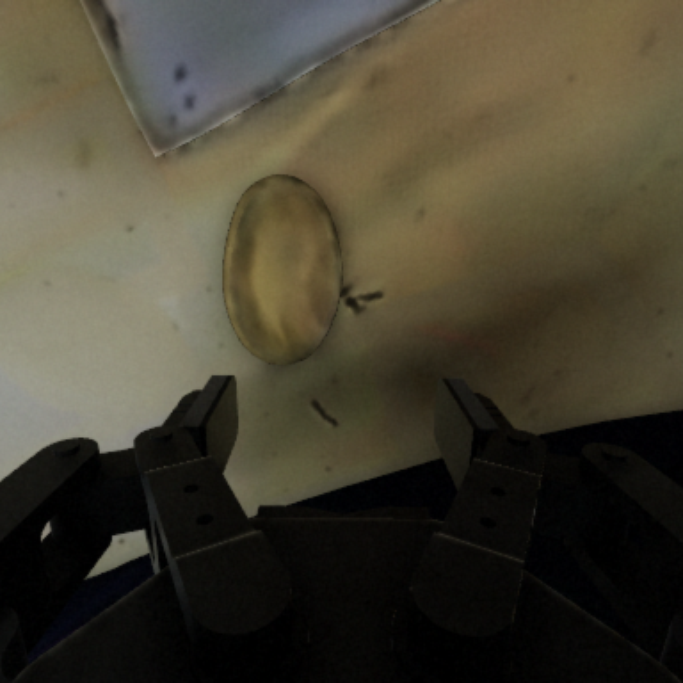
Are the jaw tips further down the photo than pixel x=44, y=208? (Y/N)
Y

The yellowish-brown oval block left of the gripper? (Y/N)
Y

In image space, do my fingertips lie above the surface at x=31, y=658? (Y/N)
Y

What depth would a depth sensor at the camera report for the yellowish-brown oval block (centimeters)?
18.4 centimeters

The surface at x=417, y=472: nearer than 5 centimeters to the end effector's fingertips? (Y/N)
N

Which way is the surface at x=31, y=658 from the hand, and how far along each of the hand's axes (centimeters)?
Left by 16.9 centimeters / down by 18.4 centimeters / forward by 6.2 centimeters

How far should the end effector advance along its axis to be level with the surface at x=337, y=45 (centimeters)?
4.9 centimeters

